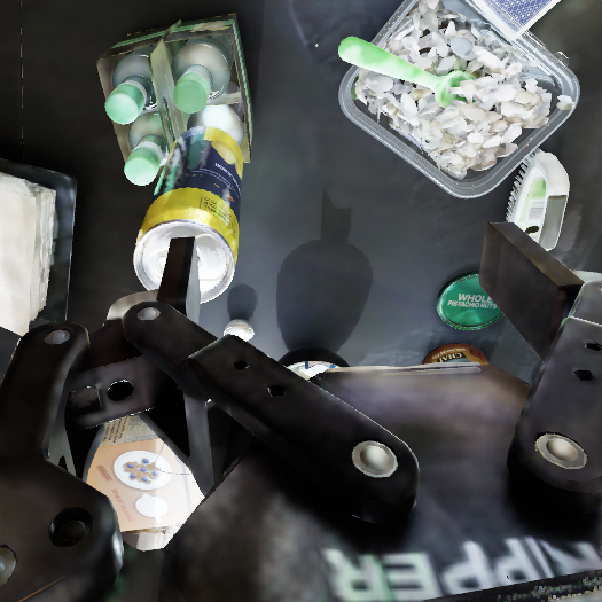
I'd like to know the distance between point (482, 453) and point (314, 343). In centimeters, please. 64.0 cm
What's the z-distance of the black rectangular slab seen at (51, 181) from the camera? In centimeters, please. It's roughly 51.8 cm from the lens.
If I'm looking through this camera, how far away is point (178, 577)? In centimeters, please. It's 7.1 cm away.
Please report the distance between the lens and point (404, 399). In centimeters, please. It's about 9.7 cm away.
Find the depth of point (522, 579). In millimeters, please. I'd say 73 mm.
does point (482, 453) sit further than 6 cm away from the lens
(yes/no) Yes.
